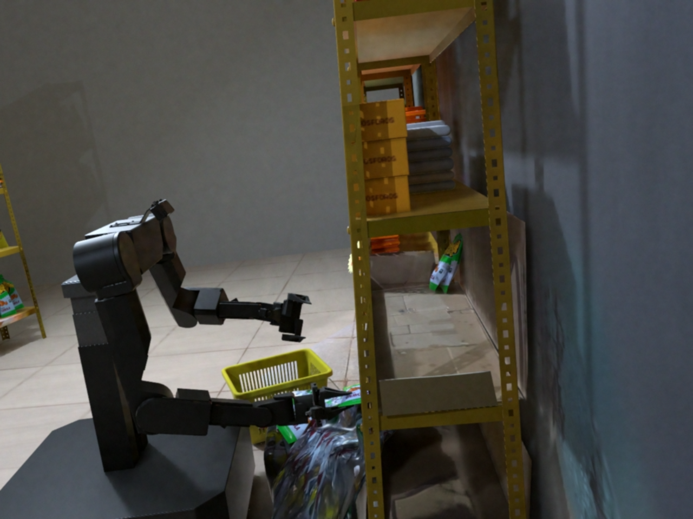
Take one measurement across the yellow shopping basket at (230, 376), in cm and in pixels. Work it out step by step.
Real size ~ 36.6 cm
Edge pixels: (227, 386), (327, 365)
Size in the image = sqrt((327 - 227)**2 + (386 - 365)**2) = 102 px
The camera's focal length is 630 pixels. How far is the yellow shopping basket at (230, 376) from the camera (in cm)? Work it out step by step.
Distance from the camera = focal length * real size / size in the image = 630 * 36.6 / 102 = 226.1 cm
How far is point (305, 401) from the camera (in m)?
1.596
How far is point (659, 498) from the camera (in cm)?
63.6
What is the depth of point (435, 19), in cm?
127.1
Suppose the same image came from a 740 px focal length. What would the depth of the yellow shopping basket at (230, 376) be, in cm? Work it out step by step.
Distance from the camera = focal length * real size / size in the image = 740 * 36.6 / 102 = 265.5 cm
